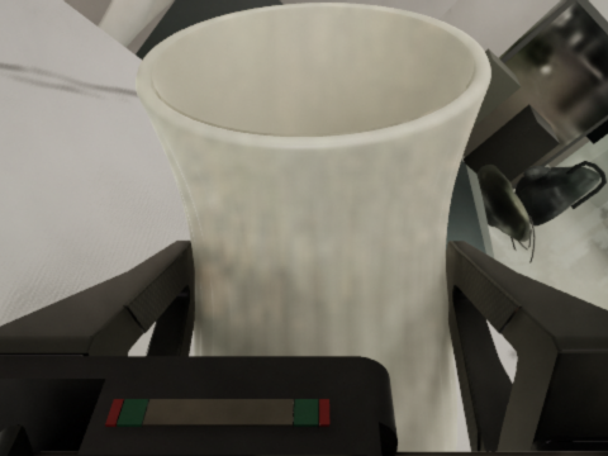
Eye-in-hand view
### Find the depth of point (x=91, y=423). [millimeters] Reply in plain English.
Approximately 95 millimeters.

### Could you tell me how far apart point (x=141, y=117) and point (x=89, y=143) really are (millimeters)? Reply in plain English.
It comes to 71 millimeters.

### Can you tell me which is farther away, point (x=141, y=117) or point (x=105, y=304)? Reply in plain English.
Probably point (x=141, y=117).

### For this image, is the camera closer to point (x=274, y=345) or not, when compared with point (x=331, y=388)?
No

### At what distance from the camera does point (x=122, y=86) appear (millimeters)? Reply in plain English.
537 millimeters.

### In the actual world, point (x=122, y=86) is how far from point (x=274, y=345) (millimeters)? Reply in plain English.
My estimate is 436 millimeters.

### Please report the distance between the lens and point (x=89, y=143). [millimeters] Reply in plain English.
Its depth is about 469 millimeters.

